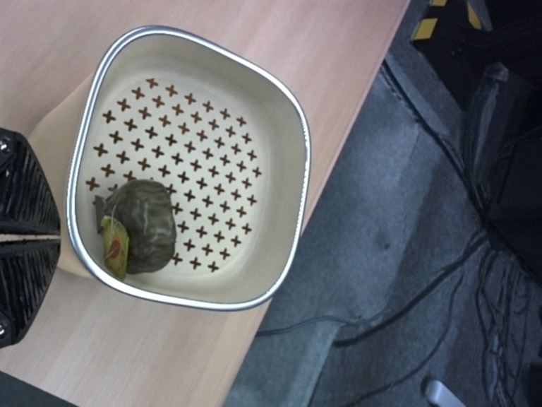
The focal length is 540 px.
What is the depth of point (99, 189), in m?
0.281
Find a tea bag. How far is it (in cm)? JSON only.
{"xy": [147, 240], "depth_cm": 25.1}
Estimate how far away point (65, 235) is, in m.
0.259
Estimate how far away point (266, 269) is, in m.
0.326
